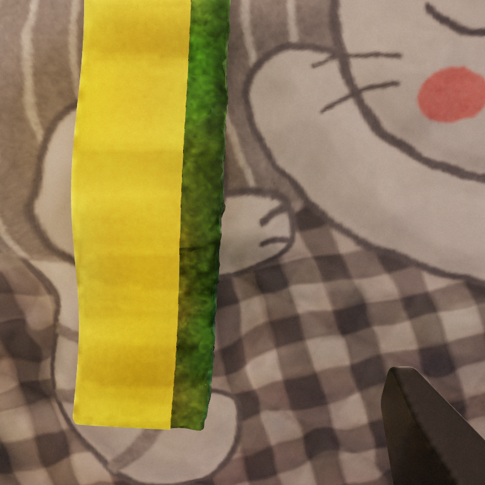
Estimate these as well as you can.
* **forward gap from the gripper tips along the approach axis to the yellow sponge at pixel x=172, y=115:** 1.5in
* **point x=475, y=113 camera depth:** 8.1in
* **end effector approach distance point x=170, y=386:** 0.7in
* **L/R of point x=475, y=113 w.r.t. gripper:** right
